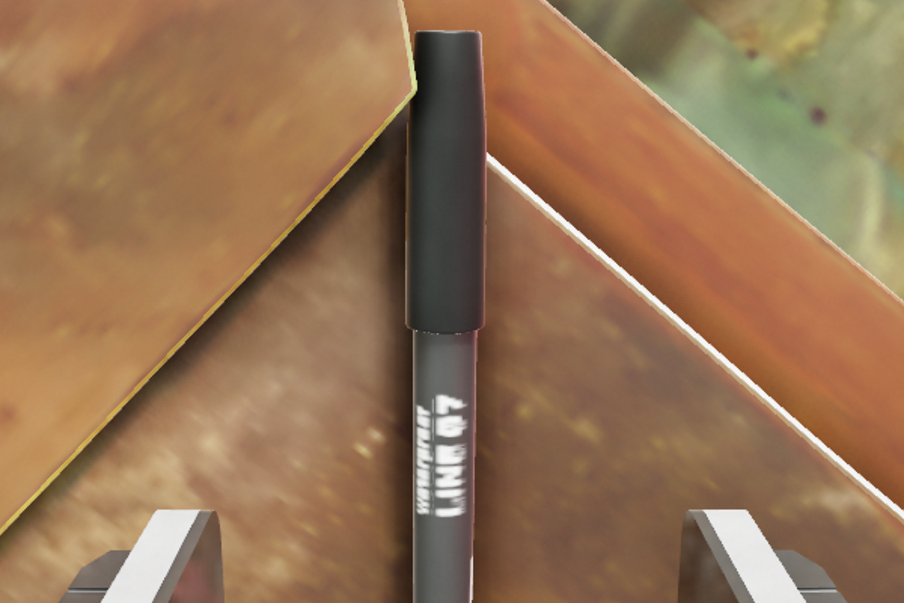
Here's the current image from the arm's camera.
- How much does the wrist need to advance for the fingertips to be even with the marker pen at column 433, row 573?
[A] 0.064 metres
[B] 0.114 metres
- [A]
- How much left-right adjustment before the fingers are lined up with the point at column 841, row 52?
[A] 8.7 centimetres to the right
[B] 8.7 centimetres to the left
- [A]
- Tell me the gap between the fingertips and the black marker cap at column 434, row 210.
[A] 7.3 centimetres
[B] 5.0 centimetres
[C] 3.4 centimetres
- [A]
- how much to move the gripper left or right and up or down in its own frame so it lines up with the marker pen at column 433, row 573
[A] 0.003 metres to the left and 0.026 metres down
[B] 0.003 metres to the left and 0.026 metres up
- [A]
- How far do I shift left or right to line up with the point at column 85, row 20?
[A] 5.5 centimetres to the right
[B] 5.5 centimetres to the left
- [B]
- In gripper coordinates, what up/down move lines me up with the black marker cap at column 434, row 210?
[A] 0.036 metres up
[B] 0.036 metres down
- [A]
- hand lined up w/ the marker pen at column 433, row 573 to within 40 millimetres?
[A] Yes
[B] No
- [A]
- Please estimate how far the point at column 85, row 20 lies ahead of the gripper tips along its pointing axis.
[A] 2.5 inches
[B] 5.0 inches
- [A]
